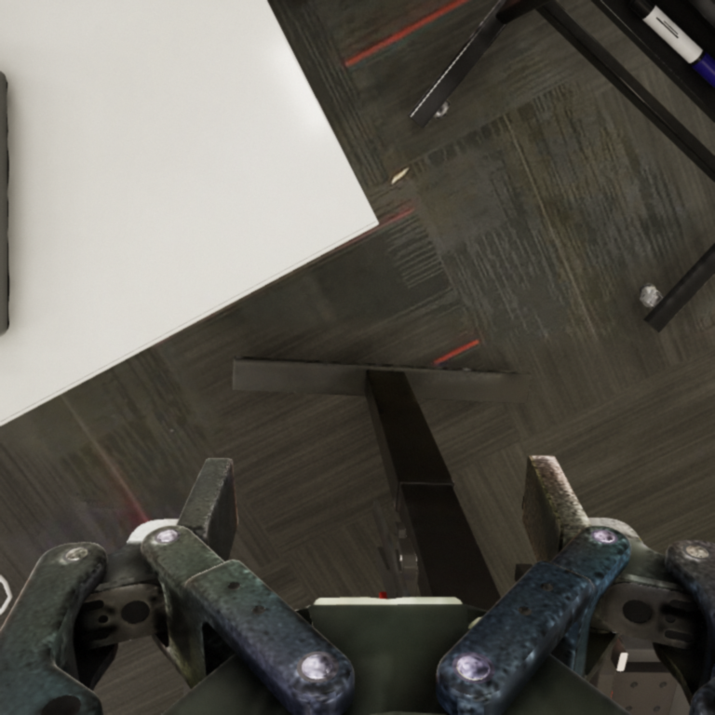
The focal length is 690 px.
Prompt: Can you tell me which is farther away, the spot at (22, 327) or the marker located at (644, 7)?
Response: the marker located at (644, 7)

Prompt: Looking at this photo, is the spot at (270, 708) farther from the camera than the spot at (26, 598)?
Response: no

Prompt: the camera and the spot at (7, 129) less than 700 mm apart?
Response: yes

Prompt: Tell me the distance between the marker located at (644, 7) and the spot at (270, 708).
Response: 855 mm

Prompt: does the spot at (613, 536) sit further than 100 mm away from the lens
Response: yes

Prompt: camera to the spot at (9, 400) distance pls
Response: 349 mm

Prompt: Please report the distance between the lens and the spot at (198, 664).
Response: 140 mm

